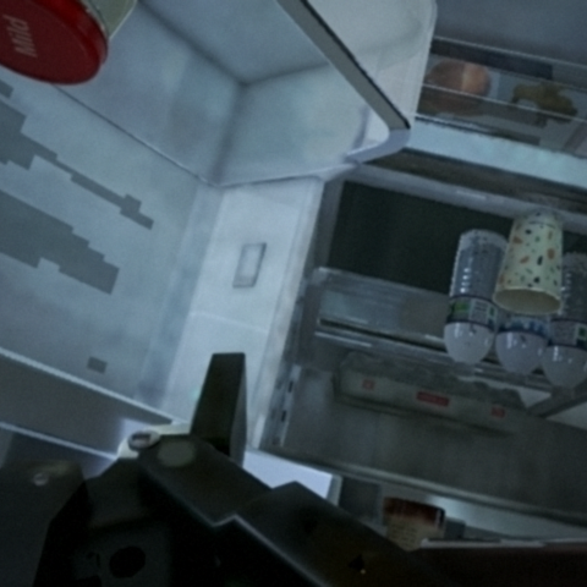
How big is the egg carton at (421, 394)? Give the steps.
Real size ≈ 28.3 cm
Endpoints: (332, 374), (525, 418)
Apparent size = √((525 - 332)² + (418 - 374)²) = 198 px
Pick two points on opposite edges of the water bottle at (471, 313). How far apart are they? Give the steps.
Real size ≈ 18.1 cm
Endpoints: (464, 363), (484, 229)
Apparent size = √((484 - 464)² + (363 - 229)²) = 135 px
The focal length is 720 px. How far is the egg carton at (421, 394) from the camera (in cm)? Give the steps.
Depth = focal length · real size / apparent size = 720 · 28.3 / 198 = 102.9 cm
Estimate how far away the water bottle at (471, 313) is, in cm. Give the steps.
Depth = focal length · real size / apparent size = 720 · 18.1 / 135 = 96.5 cm
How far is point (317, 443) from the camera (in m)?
1.205
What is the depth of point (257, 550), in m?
0.088
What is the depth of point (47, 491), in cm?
10.2
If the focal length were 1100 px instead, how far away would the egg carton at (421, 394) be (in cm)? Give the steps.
Depth = focal length · real size / apparent size = 1100 · 28.3 / 198 = 157.2 cm
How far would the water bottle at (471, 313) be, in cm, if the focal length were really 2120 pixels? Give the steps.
Depth = focal length · real size / apparent size = 2120 · 18.1 / 135 = 284.2 cm
